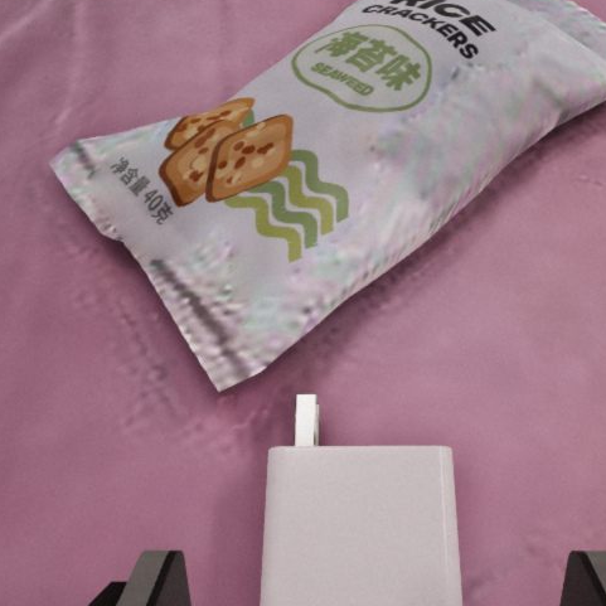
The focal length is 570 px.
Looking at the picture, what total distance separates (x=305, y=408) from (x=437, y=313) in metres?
0.061

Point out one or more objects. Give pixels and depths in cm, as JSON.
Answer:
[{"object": "white power adapter", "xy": [340, 520], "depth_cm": 14.5}, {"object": "white snack bag", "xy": [393, 81], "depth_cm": 18.5}]

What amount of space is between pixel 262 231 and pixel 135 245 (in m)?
0.047

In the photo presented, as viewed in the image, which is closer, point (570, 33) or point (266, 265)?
point (266, 265)

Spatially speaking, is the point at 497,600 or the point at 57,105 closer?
the point at 497,600

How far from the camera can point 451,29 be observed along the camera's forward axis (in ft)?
0.634

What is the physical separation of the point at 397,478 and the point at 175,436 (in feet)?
0.248

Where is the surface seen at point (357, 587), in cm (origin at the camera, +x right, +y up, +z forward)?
(1.3, -6.9, 13.8)

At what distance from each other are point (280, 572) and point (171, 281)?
0.311 ft

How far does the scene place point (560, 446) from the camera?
173 mm

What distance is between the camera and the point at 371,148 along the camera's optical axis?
179 mm

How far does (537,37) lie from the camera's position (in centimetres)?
20.4

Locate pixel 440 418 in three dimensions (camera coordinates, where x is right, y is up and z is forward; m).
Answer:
(0.044, -0.037, 0.180)

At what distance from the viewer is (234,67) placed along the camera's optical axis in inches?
9.68

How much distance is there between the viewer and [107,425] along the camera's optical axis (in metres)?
0.190

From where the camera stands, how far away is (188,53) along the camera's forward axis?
25.1 centimetres

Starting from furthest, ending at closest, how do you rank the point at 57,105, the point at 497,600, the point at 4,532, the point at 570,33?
the point at 57,105, the point at 570,33, the point at 4,532, the point at 497,600

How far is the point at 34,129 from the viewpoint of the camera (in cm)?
24.1
